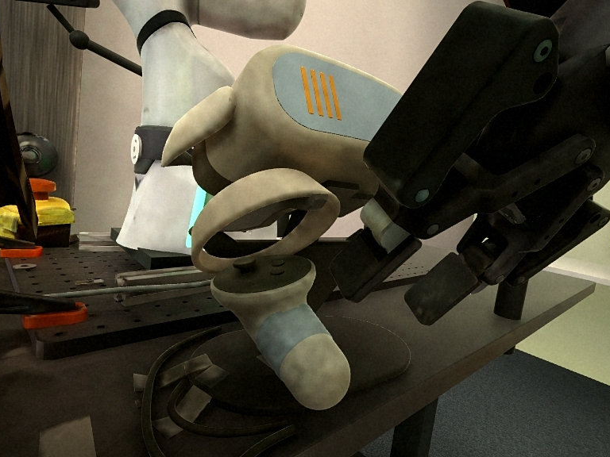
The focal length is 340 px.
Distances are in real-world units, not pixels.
Now find how far point <573, 113> is from point <550, 136>. -> About 0.9 centimeters apart.
I'd like to know which is nearer the camera: point <354, 348> or point <121, 435>. -> Point <121, 435> is nearer.
Less than 46 centimeters from the camera: is that where the hand controller at pixel <264, 310> is? Reply YES or NO. -> YES
Verify: point <348, 252> has smaller depth from the camera than point <64, 297>. Reply YES or NO. -> YES
